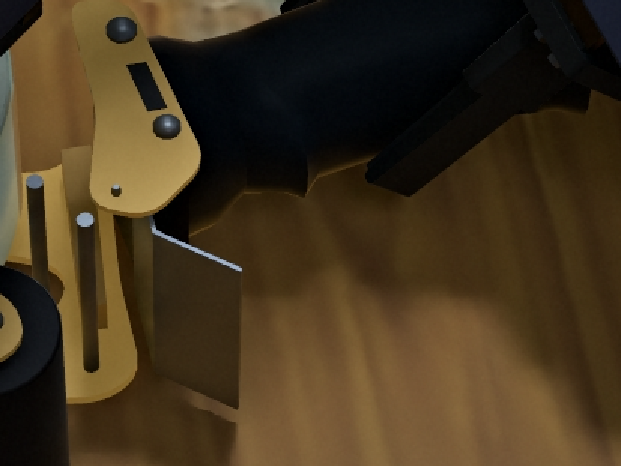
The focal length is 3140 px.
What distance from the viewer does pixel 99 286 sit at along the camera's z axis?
0.77 metres

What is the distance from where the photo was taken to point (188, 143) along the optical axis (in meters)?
0.73

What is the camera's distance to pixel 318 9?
0.78m

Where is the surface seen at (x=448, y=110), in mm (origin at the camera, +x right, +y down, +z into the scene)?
(33, -30, 761)

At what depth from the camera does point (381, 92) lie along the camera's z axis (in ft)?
2.52

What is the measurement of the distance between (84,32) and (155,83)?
0.075 feet

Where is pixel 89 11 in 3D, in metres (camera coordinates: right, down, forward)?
(-0.053, -0.053, 0.751)

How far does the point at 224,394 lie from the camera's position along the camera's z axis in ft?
2.49

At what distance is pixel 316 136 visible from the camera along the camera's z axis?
0.76 meters

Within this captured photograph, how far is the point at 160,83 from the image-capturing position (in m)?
0.74

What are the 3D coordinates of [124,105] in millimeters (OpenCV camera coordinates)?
(-44, -30, 735)

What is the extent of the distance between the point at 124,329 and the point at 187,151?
67 millimetres

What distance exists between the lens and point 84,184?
0.79 metres

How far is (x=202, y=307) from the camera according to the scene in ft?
2.41
